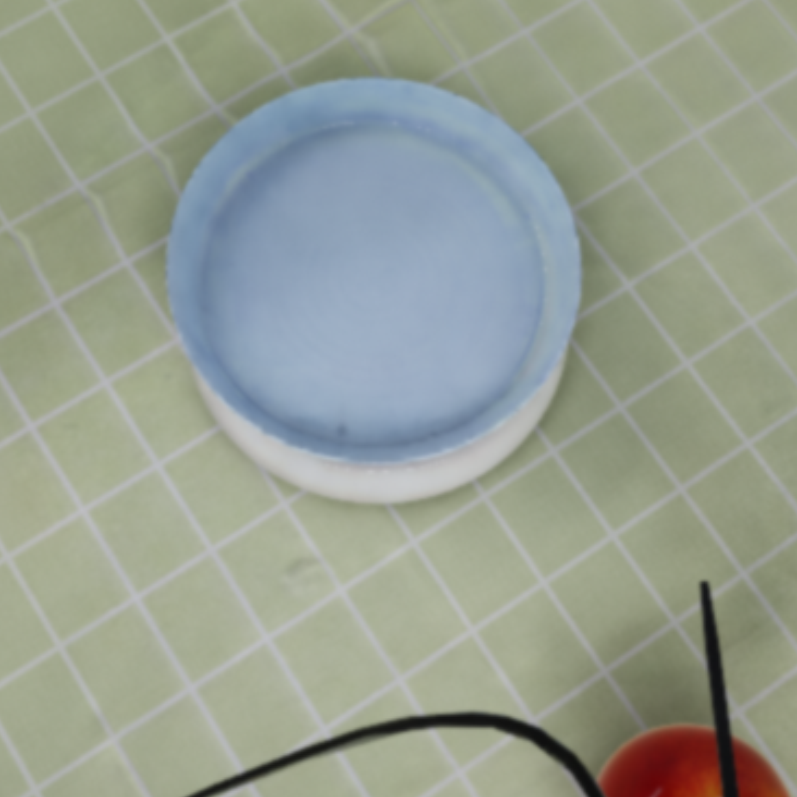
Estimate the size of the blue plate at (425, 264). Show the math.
Real size ~ 18.6 cm
Edge pixels: (166, 272), (580, 272)
Size in pixels = 580 - 166 = 414 px
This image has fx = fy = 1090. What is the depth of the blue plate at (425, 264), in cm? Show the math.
Distance from the camera = focal length * real size / size in pixels = 1090 * 18.6 / 414 = 49.0 cm
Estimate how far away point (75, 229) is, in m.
0.53
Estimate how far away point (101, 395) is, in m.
0.51
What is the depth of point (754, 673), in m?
0.49
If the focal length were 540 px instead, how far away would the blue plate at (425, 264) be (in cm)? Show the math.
Distance from the camera = focal length * real size / size in pixels = 540 * 18.6 / 414 = 24.3 cm
